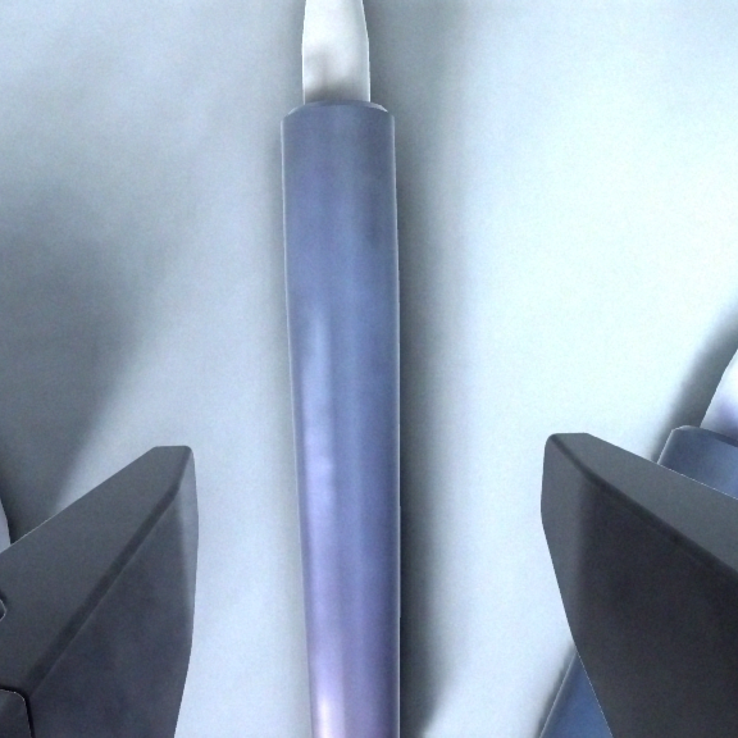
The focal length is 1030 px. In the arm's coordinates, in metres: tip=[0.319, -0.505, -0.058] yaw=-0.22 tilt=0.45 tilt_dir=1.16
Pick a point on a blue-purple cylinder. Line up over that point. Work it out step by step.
Blue-purple cylinder: pixel (320, 174)
Going straight down, the gripper lands at: (329, 472)
Offset right in the picture ≈ 0.000 m
Offset up in the picture ≈ 0.042 m
Picture right, in the arm's axes = (cos(yaw), sin(yaw)) = (cos(-0.22), sin(-0.22)) = (0.976, -0.218)
Picture up, in the arm's axes = (-sin(yaw), cos(yaw)) = (0.218, 0.976)
Move = offset right × picture right + offset up × picture up = 0.000 × (0.976, -0.218) + 0.042 × (0.218, 0.976) = (0.009, 0.041) m
Target = tip + move = (0.319, -0.505) + (0.009, 0.041) = (0.328, -0.464) m
Length of the move = √(0.009² + 0.041²) = 0.042 m
Lined up before the move (within 0.02 m)? 0.042 ≥ 0.02, so no
